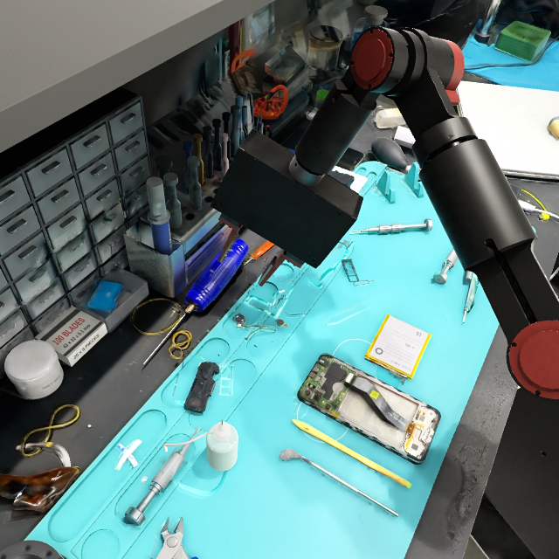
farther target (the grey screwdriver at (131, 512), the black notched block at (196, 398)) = black notched block
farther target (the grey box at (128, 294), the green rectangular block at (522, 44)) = green rectangular block
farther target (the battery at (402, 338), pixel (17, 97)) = battery at (402, 338)
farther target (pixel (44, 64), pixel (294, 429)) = pixel (294, 429)
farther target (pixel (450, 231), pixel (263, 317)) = pixel (263, 317)
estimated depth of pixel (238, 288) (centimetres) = 70.8
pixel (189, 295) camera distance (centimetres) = 65.3
